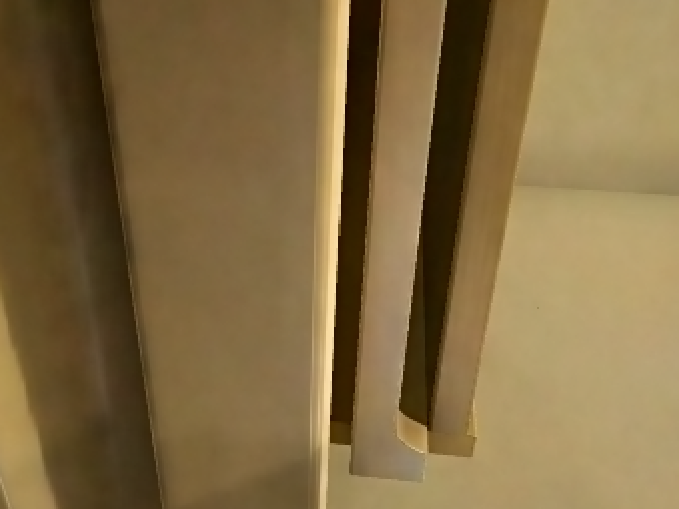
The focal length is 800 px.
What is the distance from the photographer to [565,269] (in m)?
0.804

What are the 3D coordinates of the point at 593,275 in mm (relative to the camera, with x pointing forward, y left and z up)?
(797, -241, -20)

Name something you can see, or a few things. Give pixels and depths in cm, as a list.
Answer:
- wooden panel [413,101]: 29.6 cm

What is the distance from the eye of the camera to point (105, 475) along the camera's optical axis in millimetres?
124

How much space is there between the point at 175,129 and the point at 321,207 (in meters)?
0.016

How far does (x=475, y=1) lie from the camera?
1.125 ft

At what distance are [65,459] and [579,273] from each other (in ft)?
2.406

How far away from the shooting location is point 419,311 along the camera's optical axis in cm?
51.1

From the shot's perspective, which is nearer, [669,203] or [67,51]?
[67,51]

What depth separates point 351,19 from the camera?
83.6 cm

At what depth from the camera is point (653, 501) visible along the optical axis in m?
0.551

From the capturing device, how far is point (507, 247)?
2.740 ft

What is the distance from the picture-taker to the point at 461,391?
413 millimetres

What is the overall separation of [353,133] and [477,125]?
383 millimetres

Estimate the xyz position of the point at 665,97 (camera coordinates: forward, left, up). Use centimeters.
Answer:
(90.3, -34.9, 17.0)

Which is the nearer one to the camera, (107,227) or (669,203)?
(107,227)

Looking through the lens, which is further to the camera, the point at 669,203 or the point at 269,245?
the point at 669,203
